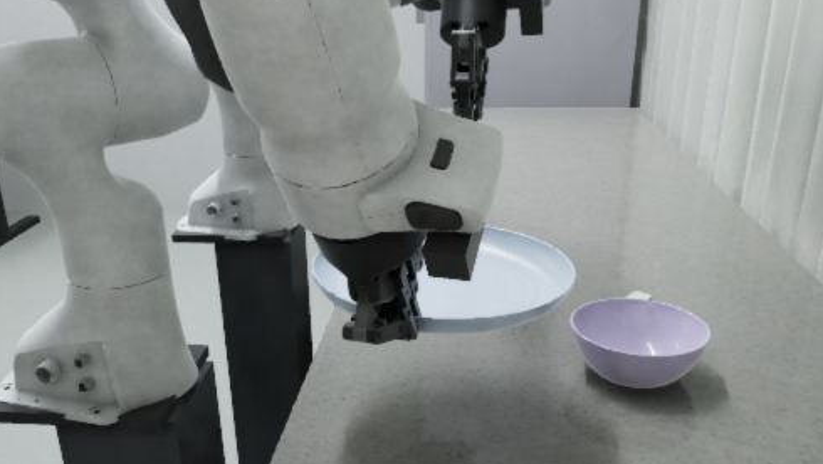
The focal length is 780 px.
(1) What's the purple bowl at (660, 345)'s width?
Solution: My estimate is 128 millimetres.
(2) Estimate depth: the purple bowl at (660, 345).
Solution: Somewhere near 838 millimetres.
